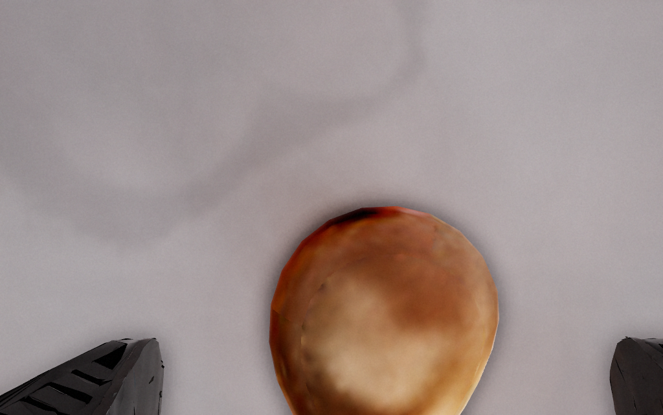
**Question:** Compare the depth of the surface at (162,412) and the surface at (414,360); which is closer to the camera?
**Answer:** surface at (414,360)

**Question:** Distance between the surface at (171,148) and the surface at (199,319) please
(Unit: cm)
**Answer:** 2.7

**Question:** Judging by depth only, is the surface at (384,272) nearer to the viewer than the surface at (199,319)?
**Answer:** Yep.

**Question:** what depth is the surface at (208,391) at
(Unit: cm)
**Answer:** 11.0

